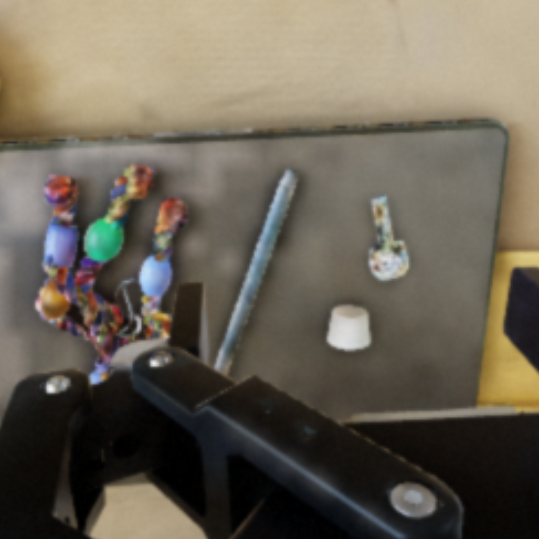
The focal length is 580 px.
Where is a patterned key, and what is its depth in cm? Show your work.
Pixel: (387, 266)
Opposite edges: (388, 207), (388, 277)
Size in pixels = 277 − 207 = 70 px
Real size ≈ 4.5 cm
Depth = focal length × real size / size in pixels = 580 × 4.5 / 70 = 37.3 cm
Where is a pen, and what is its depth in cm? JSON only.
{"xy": [266, 252], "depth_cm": 34.4}
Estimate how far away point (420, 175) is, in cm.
34.2
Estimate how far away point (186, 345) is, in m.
0.124
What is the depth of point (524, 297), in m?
0.155
